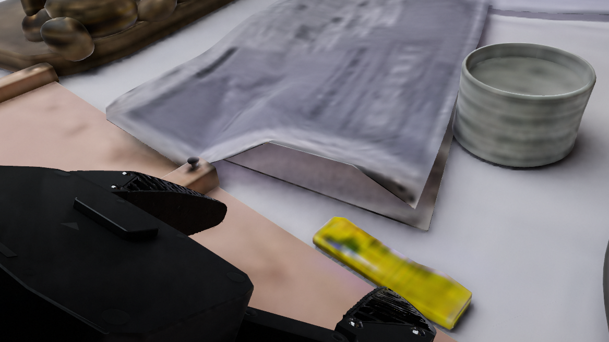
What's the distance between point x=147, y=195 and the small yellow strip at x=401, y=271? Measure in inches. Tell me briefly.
Estimated: 5.4 inches.

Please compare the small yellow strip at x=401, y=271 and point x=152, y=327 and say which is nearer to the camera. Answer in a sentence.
The closer one is point x=152, y=327.

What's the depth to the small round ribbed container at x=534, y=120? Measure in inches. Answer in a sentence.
I'd estimate 11.3 inches.

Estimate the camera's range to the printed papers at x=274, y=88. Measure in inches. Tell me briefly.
Roughly 16.1 inches.

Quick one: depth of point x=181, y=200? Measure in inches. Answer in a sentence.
The camera is 8.3 inches from point x=181, y=200.

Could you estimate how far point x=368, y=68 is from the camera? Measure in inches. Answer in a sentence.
I'd say 16.1 inches.

